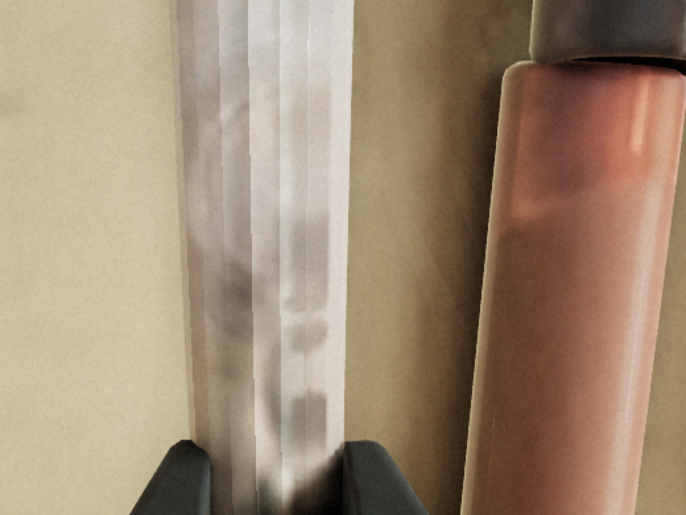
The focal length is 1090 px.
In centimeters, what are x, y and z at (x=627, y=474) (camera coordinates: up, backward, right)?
(-2.4, -12.3, 3.1)

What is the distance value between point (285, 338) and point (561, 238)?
0.04 meters

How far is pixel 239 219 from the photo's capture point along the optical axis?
0.08 meters

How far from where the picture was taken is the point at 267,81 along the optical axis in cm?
7.9

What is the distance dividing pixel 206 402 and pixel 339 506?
15mm

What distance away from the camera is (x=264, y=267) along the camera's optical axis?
0.08 metres

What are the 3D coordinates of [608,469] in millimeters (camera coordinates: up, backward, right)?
(-23, -121, 29)

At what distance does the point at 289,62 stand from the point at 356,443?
3.1 centimetres

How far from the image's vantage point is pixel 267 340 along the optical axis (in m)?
0.08

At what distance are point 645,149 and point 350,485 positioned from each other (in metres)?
0.05

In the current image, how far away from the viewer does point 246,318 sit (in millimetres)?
82

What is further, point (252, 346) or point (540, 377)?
point (540, 377)

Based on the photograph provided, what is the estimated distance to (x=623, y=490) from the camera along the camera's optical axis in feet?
0.40

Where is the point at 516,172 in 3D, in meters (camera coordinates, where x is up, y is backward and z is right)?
(0.009, -0.121, 0.019)

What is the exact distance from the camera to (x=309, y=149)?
81mm

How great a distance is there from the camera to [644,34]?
0.11 m

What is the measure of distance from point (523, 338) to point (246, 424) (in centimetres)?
4.5

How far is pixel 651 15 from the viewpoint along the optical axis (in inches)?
4.29
